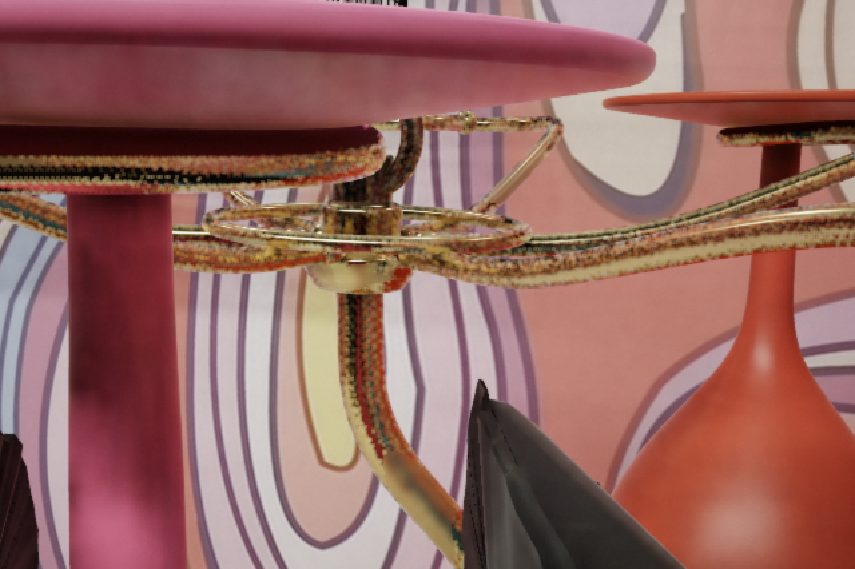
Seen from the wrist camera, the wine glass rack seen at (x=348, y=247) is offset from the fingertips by 9mm right.
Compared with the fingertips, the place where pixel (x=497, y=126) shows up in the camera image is higher.
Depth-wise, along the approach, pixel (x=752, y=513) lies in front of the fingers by 91mm.
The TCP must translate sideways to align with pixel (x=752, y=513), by 90mm right.
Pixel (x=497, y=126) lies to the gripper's right.
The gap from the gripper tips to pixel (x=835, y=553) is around 163mm.
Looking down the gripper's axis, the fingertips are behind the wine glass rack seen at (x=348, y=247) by 72mm.
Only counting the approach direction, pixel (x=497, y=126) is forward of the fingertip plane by 210mm.
